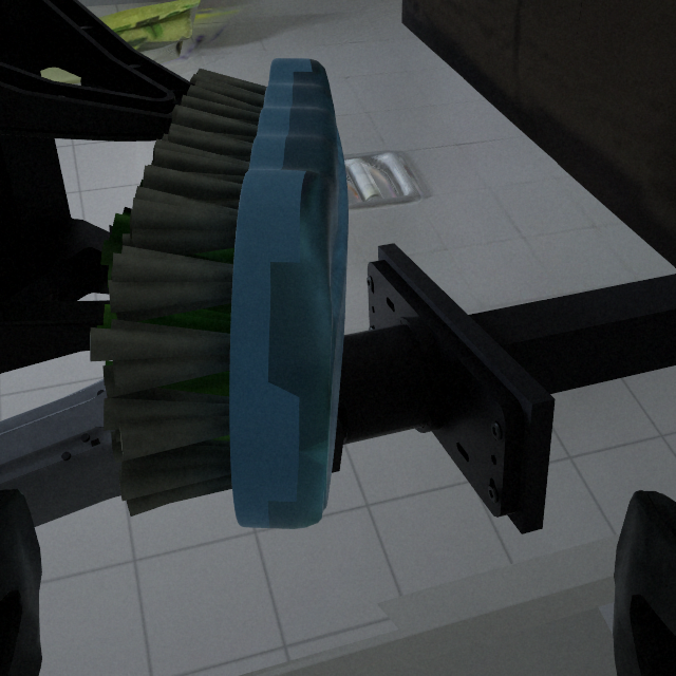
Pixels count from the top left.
(1) Determine if pixel column 420, row 333 is positioned left of the end effector. Write 1 for yes and 0 for no.
Solution: 0
(2) In this image, is pixel column 334, row 371 less than 5 cm from the tips of the fingers? Write 1 for yes and 0 for no.
Solution: 1
(3) Relative to my fingertips, how far to the side is pixel column 167, row 373? In cm, please.
Solution: I'd say 2.2 cm to the left.
(4) how far is pixel column 420, row 333 in front of gripper along the direction its pointing
In cm, please.
Solution: Still 30.7 cm.
(5) Determine the axial distance between the fingertips and pixel column 167, row 373. In cm, please.
Solution: Approximately 2.1 cm.
